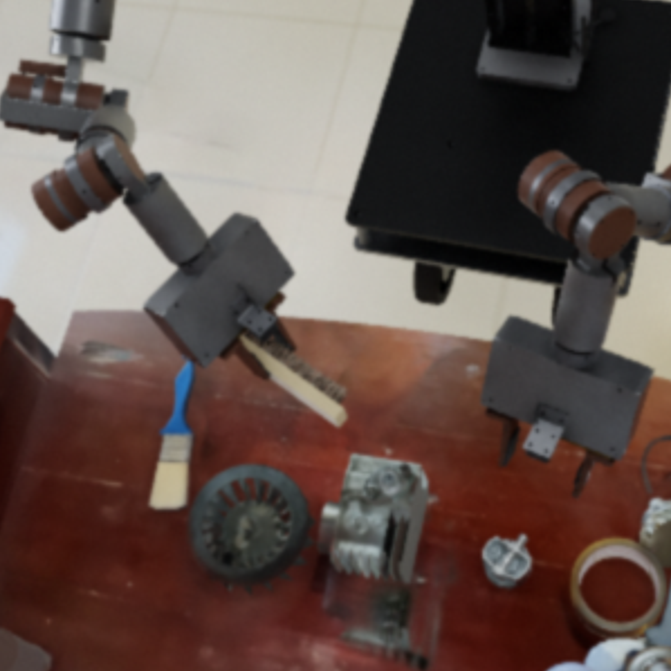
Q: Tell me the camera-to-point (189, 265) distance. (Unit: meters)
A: 1.3 meters
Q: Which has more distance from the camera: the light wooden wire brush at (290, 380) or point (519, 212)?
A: point (519, 212)
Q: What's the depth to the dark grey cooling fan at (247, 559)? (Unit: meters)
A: 1.4 meters
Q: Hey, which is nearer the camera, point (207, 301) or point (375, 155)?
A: point (207, 301)
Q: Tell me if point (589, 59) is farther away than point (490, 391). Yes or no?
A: yes
